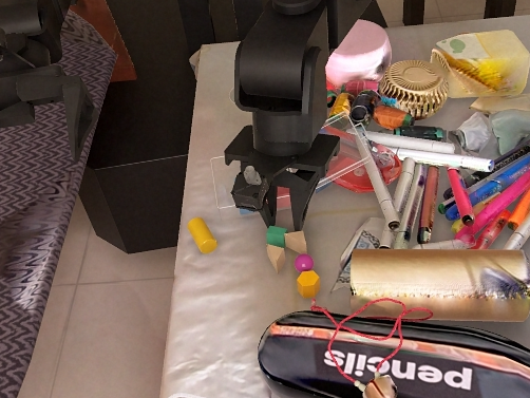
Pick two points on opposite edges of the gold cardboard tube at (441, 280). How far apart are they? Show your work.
Physical size ≈ 6.4 cm
Edges: (441, 249), (441, 319)
Size in pixels = 319 - 249 = 70 px
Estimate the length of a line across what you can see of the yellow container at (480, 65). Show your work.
Physical size ≈ 7.7 cm
Edges: (478, 32), (483, 95)
Size in pixels = √((483 - 478)² + (95 - 32)²) = 63 px
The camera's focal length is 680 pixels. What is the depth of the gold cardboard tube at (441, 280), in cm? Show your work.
Distance from the camera = focal length × physical size / size in pixels = 680 × 6.4 / 70 = 62.2 cm
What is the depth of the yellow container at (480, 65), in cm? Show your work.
Distance from the camera = focal length × physical size / size in pixels = 680 × 7.7 / 63 = 83.1 cm
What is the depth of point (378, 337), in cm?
57.4
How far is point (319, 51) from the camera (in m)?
0.605
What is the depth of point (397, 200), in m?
0.735
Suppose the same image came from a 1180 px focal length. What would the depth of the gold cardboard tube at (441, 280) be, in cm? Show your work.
Distance from the camera = focal length × physical size / size in pixels = 1180 × 6.4 / 70 = 107.9 cm
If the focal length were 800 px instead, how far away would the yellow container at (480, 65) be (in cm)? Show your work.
Distance from the camera = focal length × physical size / size in pixels = 800 × 7.7 / 63 = 97.8 cm
